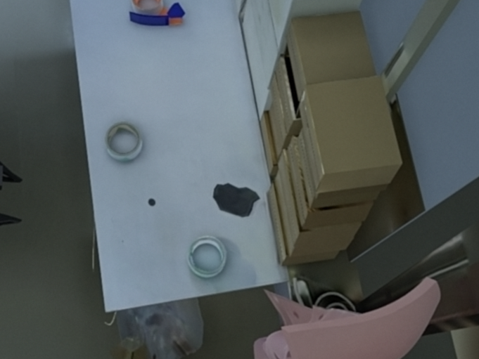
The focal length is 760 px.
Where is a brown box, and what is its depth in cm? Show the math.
Pixel: (340, 146)
Edge pixels: (340, 80), (360, 187)
Apparent size = sqrt((360 - 340)**2 + (187 - 80)**2) = 109 px
Actual size ~ 18.9 cm
Depth = focal length * actual size / apparent size = 760 * 18.9 / 109 = 131.8 cm
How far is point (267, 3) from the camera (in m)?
1.654
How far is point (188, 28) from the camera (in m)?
2.075
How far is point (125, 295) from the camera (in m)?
1.831
